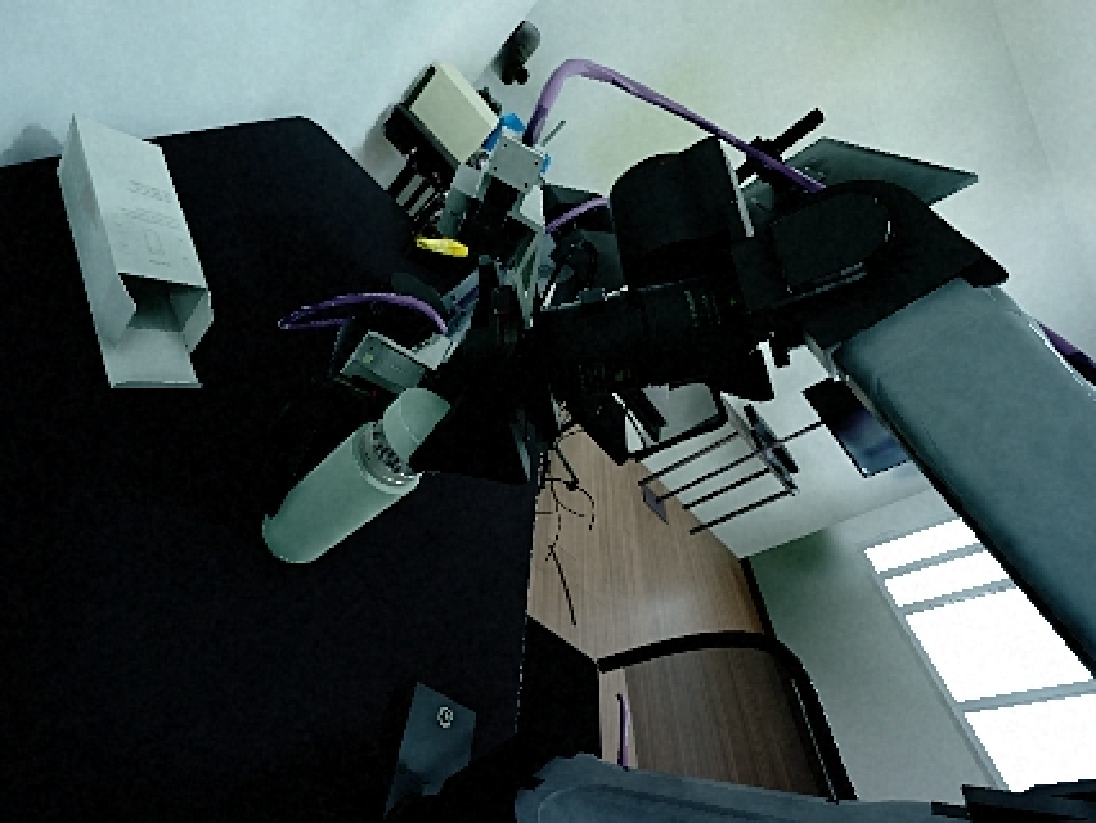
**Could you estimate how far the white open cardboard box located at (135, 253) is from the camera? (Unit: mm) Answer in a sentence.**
The z-distance from the camera to the white open cardboard box located at (135, 253) is 367 mm.

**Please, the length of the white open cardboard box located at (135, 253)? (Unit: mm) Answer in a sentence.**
The actual length of the white open cardboard box located at (135, 253) is close to 247 mm.

